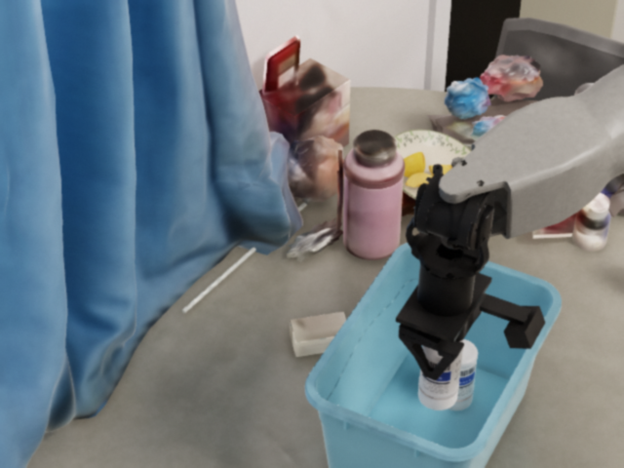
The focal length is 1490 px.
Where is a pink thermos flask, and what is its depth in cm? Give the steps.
Position in the image: (369, 238)
Opposite edges: (337, 203), (401, 206)
Span in the image = sqrt((401 - 337)**2 + (206 - 203)**2) = 64 px
Actual span ~ 8.8 cm
Depth = focal length * actual span / span in the image = 1490 * 8.8 / 64 = 204.9 cm
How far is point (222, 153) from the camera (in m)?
1.932
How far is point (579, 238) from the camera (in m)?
2.081
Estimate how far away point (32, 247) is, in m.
1.608
